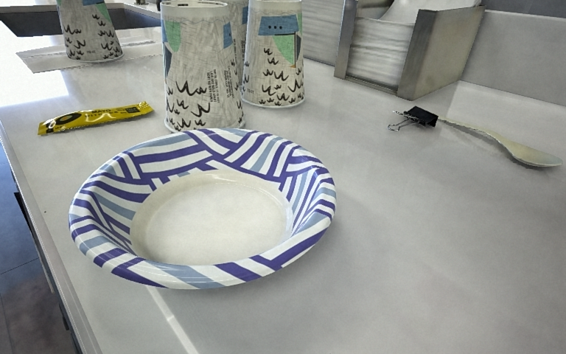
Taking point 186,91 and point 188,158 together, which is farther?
point 186,91

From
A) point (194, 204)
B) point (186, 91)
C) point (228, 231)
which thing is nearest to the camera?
point (228, 231)

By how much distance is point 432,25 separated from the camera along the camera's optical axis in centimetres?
37.2

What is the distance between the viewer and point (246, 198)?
23.1 centimetres

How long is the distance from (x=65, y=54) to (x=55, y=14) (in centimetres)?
81.0

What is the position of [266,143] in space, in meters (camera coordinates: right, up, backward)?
(-0.013, 0.026, -0.239)

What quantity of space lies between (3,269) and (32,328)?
34.5 centimetres

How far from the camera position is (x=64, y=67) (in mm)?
475

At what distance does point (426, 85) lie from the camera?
1.422 feet

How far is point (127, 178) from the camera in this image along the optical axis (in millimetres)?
204

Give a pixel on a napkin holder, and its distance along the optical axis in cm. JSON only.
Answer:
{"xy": [441, 39], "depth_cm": 40.2}

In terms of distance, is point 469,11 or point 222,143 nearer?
point 222,143

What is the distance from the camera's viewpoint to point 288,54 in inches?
14.08

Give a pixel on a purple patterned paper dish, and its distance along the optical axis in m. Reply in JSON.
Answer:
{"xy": [163, 200], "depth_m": 0.225}

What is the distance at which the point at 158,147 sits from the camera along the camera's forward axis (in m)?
0.225

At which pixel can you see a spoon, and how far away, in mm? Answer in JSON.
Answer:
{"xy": [522, 153], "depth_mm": 307}

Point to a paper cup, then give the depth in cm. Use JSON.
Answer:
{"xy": [268, 65], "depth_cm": 35.9}

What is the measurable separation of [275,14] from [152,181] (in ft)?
0.748

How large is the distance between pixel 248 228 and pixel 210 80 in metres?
0.156

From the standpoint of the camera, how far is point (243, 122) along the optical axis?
0.337 m

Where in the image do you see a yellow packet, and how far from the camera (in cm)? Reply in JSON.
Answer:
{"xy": [56, 124], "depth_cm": 31.2}

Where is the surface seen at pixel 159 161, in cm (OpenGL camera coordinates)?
(-9.0, 1.1, -22.6)
